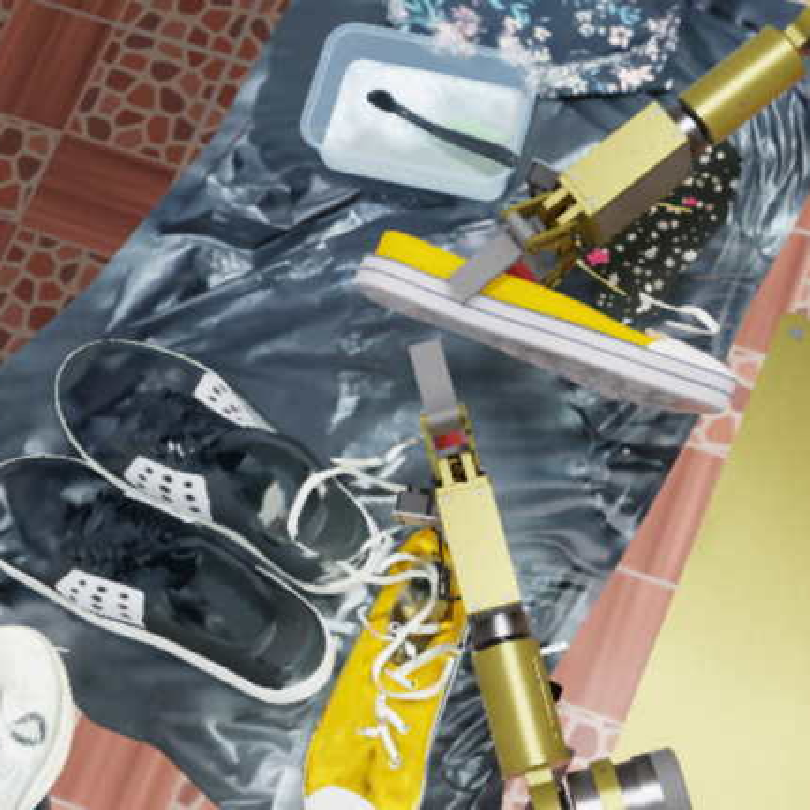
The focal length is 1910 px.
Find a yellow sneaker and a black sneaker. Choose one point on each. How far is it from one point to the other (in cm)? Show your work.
Yellow sneaker: pixel (615, 370), depth ≈ 138.1 cm
Black sneaker: pixel (70, 542), depth ≈ 155.3 cm
Difference in the image plane ≈ 44.5 cm
Depth difference = 155.3 − 138.1 = 17.2 cm
Distance = √(difference in the image plane² + depth difference²) = √(44.5² + 17.2²) = 47.7 cm
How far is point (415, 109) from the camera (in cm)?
173.2
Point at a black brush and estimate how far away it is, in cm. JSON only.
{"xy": [449, 135], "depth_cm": 168.6}
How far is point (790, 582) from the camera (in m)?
1.682
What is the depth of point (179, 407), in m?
1.582
